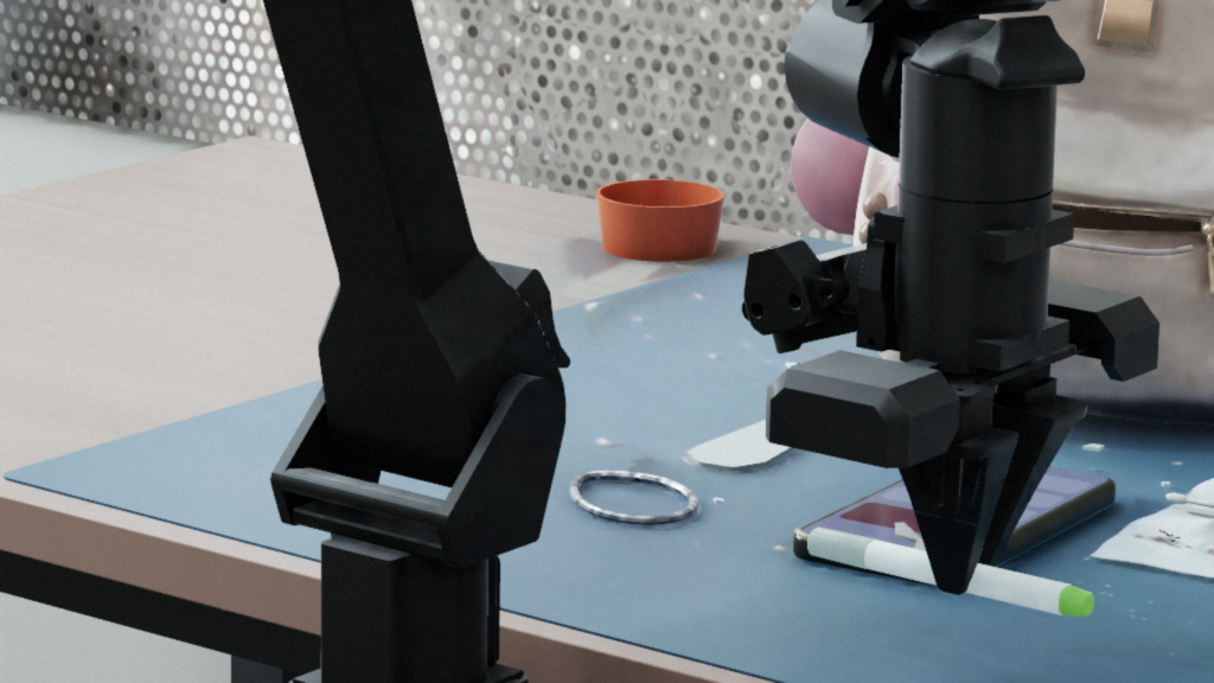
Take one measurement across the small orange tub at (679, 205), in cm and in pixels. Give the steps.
Real size ≈ 6.3 cm
Edges: (599, 220), (720, 220)
Size in the image = 720 − 599 = 121 px
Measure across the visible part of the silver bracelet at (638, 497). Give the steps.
Real size ≈ 5.7 cm
Edges: (569, 491), (698, 504)
Size in the image = √((698 − 569)² + (504 − 491)²) = 130 px
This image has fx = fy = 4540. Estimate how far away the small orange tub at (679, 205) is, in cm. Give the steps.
Distance from the camera = focal length × real size / size in the image = 4540 × 6.3 / 121 = 236.4 cm
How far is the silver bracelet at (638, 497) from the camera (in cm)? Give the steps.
Distance from the camera = focal length × real size / size in the image = 4540 × 5.7 / 130 = 199.1 cm
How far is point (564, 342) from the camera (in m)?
2.21
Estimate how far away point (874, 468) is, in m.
2.00
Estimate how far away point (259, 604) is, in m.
1.86
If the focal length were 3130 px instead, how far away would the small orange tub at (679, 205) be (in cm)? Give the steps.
Distance from the camera = focal length × real size / size in the image = 3130 × 6.3 / 121 = 163.0 cm
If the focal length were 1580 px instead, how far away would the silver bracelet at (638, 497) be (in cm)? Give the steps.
Distance from the camera = focal length × real size / size in the image = 1580 × 5.7 / 130 = 69.3 cm
